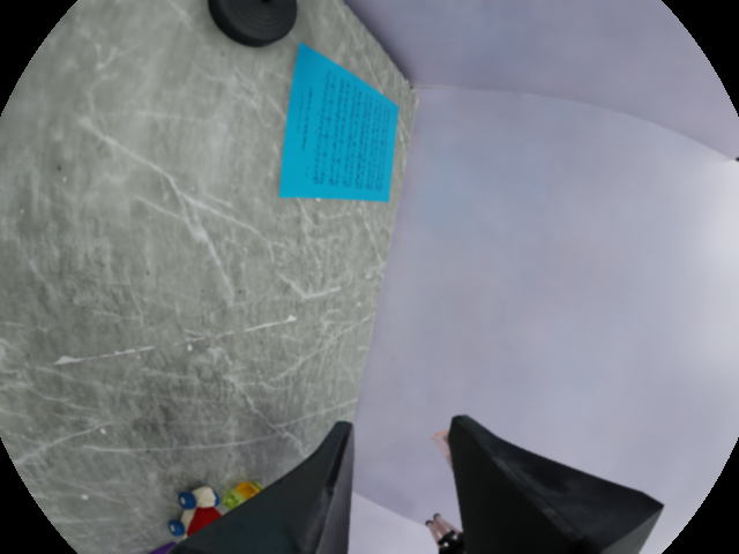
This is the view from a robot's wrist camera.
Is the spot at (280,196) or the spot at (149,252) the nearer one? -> the spot at (149,252)
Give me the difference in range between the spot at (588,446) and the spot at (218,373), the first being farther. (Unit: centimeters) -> 12.4 centimeters
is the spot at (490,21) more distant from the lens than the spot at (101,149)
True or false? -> true
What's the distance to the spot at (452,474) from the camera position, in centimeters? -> 56.9 centimeters
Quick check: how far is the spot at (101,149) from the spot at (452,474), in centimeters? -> 86.6 centimeters
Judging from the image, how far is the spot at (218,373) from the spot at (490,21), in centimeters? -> 66.7 centimeters
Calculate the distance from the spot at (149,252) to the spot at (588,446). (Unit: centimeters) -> 84.4 centimeters
